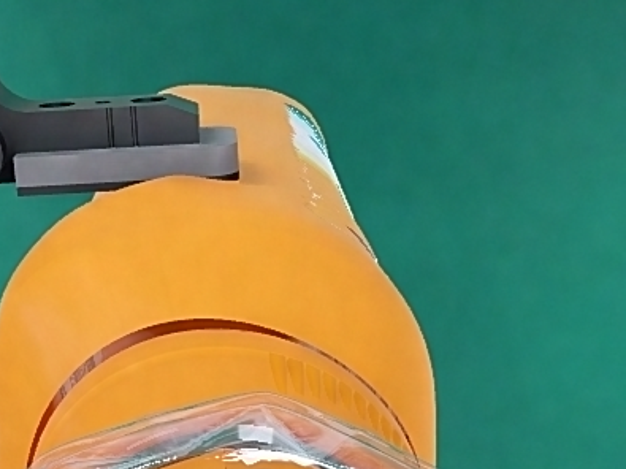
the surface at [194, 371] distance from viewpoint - 158 millimetres
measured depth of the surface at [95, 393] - 162 millimetres
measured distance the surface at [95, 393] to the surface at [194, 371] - 14 millimetres
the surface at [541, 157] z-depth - 438 millimetres
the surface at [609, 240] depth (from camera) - 430 millimetres
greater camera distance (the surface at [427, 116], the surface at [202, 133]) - the surface at [427, 116]
